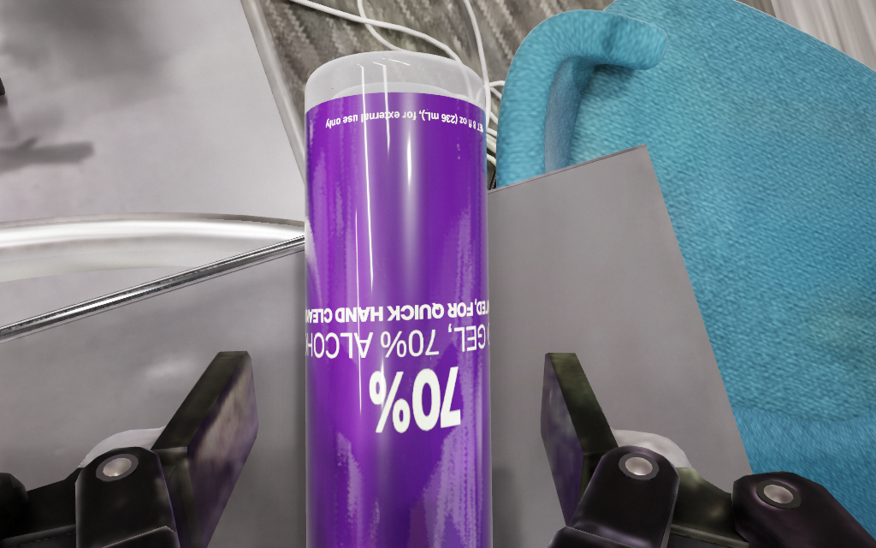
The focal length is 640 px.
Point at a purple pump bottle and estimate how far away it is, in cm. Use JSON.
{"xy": [366, 460], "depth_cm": 14.2}
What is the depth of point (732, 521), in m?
0.094
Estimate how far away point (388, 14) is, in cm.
108.1
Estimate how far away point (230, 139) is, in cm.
101.2
